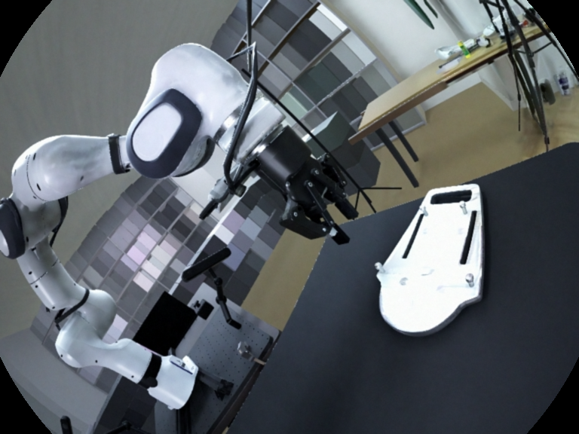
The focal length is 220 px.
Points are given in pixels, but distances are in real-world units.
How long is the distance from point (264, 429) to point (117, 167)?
538 mm

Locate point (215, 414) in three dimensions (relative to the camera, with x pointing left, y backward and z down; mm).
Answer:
(188, -379, 501)

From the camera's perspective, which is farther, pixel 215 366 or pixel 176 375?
pixel 215 366

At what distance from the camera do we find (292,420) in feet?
0.855

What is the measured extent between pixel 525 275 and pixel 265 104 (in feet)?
1.197

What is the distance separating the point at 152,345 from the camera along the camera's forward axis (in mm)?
870

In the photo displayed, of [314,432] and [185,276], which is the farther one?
[185,276]

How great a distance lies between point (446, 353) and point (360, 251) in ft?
0.972

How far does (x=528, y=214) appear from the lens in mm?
189

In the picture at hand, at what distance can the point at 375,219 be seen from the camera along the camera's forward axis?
502mm

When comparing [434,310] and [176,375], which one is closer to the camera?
[434,310]

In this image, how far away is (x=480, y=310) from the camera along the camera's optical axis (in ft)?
0.618

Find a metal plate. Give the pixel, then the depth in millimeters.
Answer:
(421, 261), 302 millimeters

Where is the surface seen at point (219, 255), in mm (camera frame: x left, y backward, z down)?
(207, -628, 115)

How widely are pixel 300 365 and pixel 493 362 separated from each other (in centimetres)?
32.5

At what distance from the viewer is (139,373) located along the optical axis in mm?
378

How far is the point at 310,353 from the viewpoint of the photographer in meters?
0.360

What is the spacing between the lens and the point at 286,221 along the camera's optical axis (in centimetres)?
25.8
